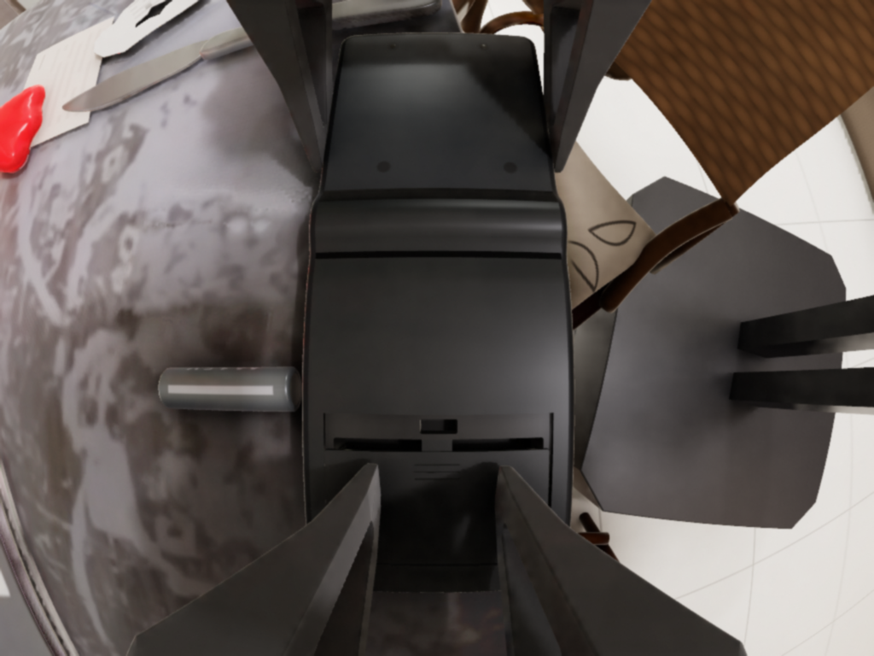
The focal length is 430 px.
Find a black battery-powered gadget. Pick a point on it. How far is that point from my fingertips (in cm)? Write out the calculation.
Where the fingertips would meet: pixel (438, 483), depth: about 10.8 cm
Black battery-powered gadget: pixel (417, 339), depth: about 11.4 cm
Forward = object depth - fingertip depth = 11.4 - 10.8 = 0.6 cm
Right of the fingertips: about -0.5 cm
Down from the fingertips: about -3.7 cm
Distance = sqrt(forward^2 + right^2 + down^2) = sqrt(0.6^2 + (-0.5)^2 + (-3.7)^2) = 3.8 cm
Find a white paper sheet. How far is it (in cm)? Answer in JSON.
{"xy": [61, 62], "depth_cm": 15.3}
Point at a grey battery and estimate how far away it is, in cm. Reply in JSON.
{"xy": [240, 383], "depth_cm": 12.3}
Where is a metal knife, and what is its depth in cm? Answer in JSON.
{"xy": [125, 84], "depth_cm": 14.7}
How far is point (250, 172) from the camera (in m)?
0.145
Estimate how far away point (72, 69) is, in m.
0.152
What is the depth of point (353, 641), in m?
0.076
